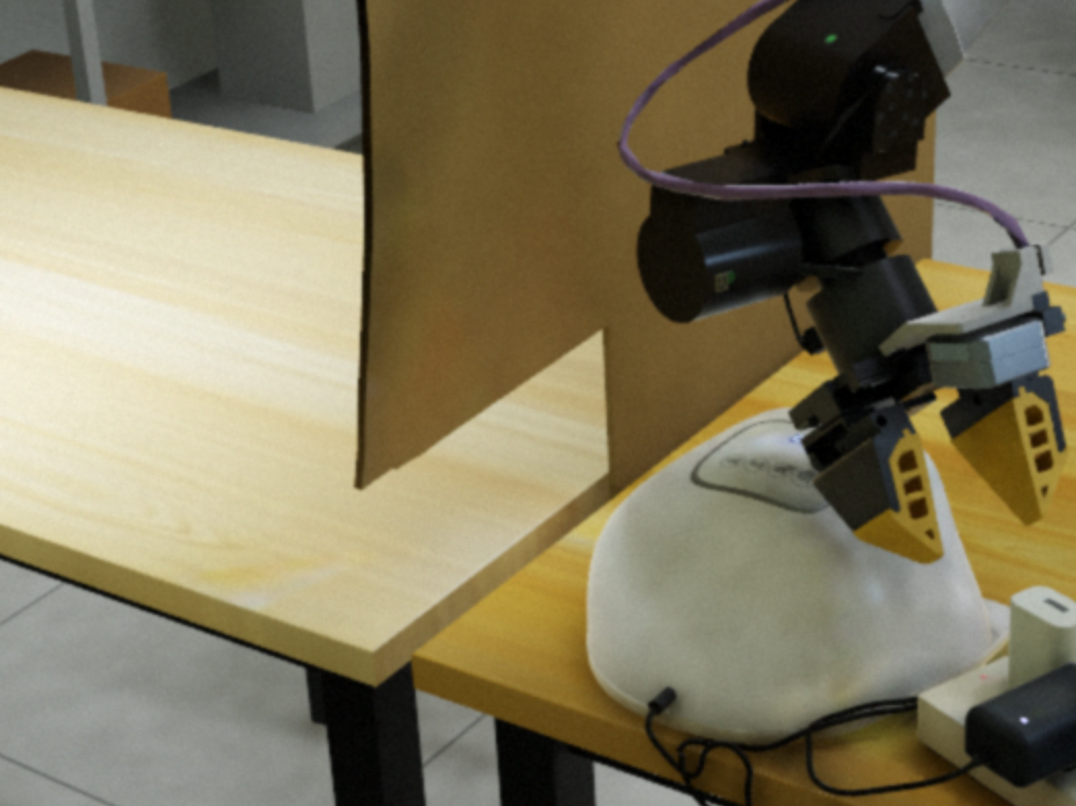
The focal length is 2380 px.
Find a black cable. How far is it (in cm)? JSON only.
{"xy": [821, 722], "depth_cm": 119.2}
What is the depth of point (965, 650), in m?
1.228
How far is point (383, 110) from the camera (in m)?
1.143
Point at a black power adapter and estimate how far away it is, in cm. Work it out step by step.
Pixel: (1070, 708)
Edges: (1026, 681), (1068, 770)
Size in pixels = sqrt((1068 - 1026)^2 + (770 - 681)^2) = 98 px
True size ≈ 4.5 cm
Depth = focal length * true size / size in pixels = 2380 * 4.5 / 98 = 109.3 cm
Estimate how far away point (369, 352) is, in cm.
120.2
